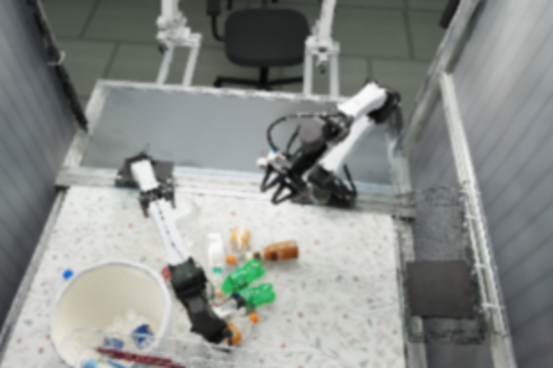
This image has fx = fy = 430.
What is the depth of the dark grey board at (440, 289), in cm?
103.4
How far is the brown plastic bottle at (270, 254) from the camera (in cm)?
130.9
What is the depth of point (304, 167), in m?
1.121
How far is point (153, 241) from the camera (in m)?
1.402
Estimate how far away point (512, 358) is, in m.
0.816
